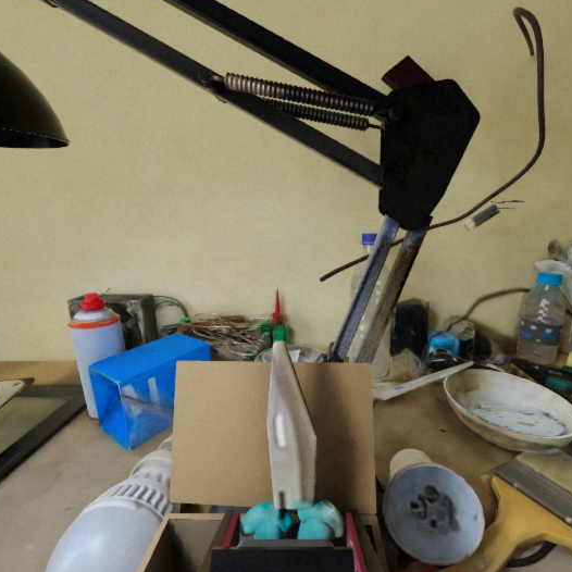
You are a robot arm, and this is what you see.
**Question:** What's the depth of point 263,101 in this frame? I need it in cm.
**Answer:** 16.4

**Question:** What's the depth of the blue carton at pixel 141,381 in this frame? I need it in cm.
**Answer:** 33.6

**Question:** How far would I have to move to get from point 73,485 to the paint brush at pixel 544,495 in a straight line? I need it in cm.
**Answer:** 43.0

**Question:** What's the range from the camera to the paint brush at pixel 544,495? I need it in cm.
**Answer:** 24.2

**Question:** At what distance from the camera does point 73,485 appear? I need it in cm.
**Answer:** 29.5

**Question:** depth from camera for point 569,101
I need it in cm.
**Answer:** 43.9

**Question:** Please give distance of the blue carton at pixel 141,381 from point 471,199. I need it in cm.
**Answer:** 54.8

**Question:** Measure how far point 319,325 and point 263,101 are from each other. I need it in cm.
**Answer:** 41.5

